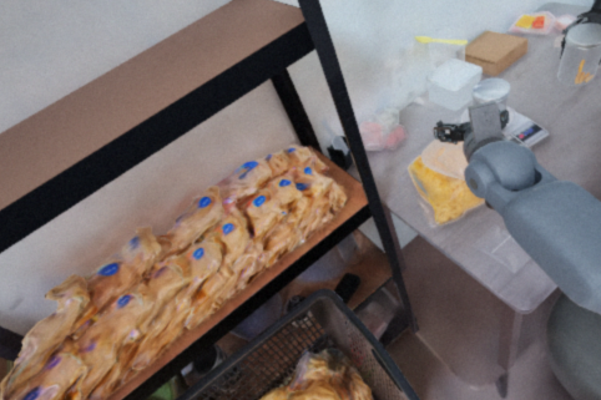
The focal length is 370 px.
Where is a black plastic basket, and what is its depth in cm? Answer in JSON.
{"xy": [326, 315], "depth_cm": 87.6}
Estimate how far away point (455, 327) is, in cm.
144.1
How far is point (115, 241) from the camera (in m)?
0.924
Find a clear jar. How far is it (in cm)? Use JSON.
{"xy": [590, 66], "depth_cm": 97.5}
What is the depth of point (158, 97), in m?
0.555
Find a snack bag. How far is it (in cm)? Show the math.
Location: (39, 353)
Edge pixels: (26, 334), (50, 365)
Apparent size = √((50 - 26)² + (365 - 334)²) = 39 px
Actual size ≈ 7.8 cm
Distance = focal length × actual size / apparent size = 370 × 7.8 / 39 = 74.0 cm
